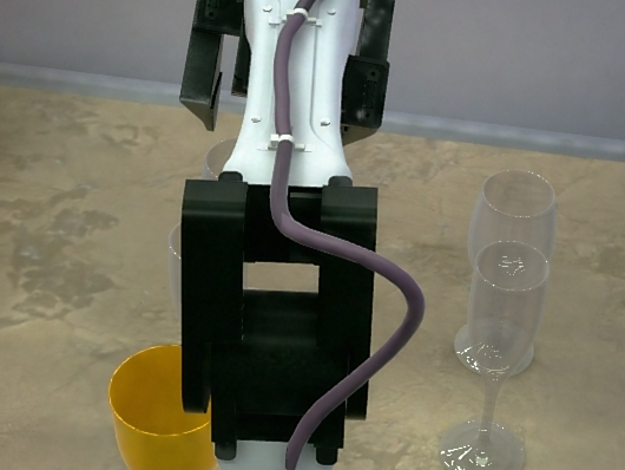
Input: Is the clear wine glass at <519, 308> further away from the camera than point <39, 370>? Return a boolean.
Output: false
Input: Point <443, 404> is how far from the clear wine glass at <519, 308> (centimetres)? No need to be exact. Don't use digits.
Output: twenty-one centimetres
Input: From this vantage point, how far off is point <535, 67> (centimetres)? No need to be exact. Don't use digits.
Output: one hundred forty-three centimetres
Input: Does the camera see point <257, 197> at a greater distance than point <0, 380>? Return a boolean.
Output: false
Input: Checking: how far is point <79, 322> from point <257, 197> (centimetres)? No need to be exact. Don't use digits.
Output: sixty-two centimetres
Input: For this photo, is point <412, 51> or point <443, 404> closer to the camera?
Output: point <443, 404>
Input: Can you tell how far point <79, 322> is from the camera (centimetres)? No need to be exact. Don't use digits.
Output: one hundred twenty-seven centimetres
